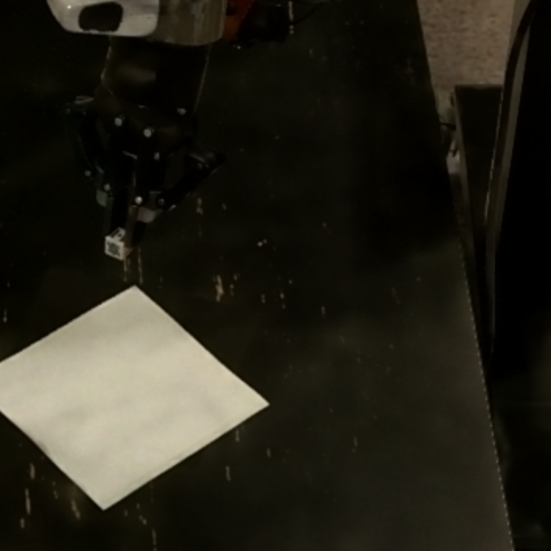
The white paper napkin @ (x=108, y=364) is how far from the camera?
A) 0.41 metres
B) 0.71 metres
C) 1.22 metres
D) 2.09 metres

D

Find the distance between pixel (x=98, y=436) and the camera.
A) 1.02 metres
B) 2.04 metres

B

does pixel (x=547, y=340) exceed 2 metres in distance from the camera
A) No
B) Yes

B

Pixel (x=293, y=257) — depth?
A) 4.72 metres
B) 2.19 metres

B

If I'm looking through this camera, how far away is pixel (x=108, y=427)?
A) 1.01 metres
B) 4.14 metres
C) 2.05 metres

C

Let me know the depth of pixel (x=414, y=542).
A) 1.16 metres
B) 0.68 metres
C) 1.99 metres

C

